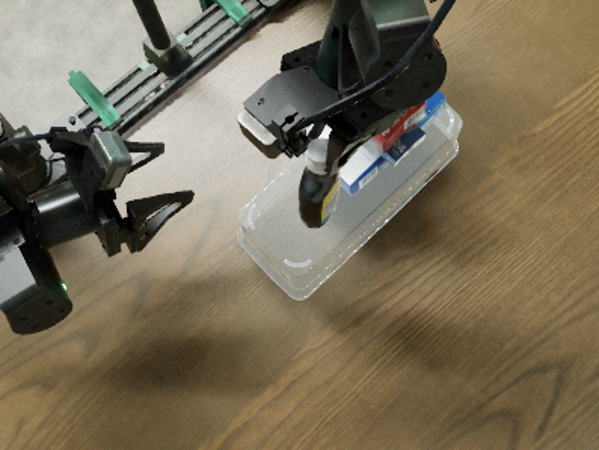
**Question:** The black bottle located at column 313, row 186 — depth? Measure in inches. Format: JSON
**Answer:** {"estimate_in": 25.7}

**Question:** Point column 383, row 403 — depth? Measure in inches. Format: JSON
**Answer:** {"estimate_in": 33.2}

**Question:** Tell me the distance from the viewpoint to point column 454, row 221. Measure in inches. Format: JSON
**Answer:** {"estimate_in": 35.5}

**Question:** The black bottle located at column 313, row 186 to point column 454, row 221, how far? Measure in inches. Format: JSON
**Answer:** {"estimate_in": 12.6}

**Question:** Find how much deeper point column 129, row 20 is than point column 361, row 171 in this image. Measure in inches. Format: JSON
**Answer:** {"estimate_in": 41.2}

